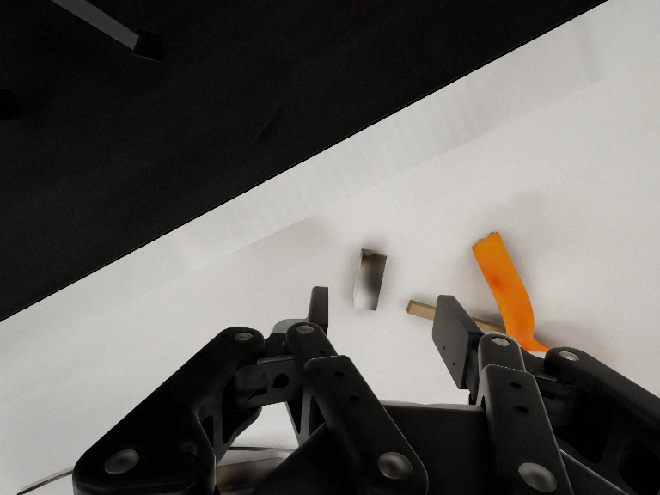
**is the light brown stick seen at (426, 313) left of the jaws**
No.

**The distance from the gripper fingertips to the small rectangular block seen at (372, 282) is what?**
0.043 m.

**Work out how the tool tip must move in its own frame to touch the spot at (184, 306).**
Left by 0.109 m, down by 0.024 m, forward by 0.052 m.

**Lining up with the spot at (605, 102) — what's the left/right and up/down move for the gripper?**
Right by 0.120 m, up by 0.090 m.

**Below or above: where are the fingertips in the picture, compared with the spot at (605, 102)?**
Below.

